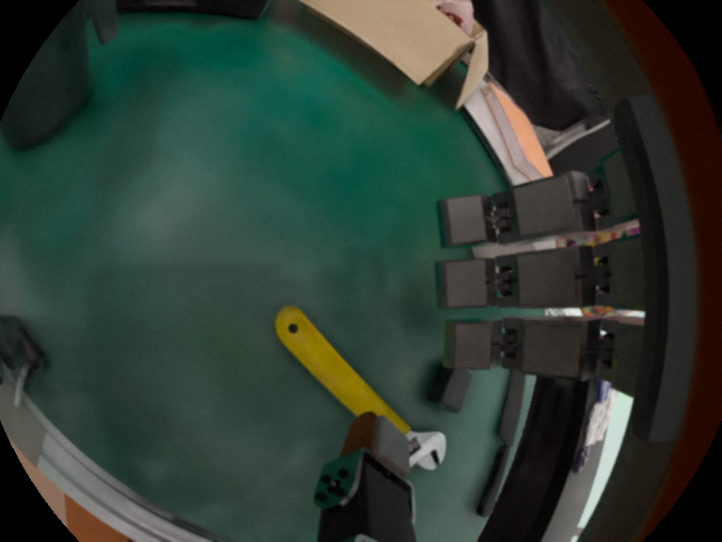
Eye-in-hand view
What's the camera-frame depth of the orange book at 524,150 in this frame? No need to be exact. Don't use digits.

forty centimetres

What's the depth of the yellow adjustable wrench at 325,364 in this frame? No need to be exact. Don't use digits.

eighteen centimetres

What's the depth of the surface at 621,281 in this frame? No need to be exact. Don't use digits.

seven centimetres

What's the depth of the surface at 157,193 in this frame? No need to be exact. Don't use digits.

fifteen centimetres

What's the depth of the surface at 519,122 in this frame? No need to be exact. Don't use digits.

forty-six centimetres

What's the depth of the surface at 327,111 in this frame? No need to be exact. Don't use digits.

twenty-five centimetres

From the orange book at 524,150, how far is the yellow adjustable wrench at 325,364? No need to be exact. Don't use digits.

forty-nine centimetres

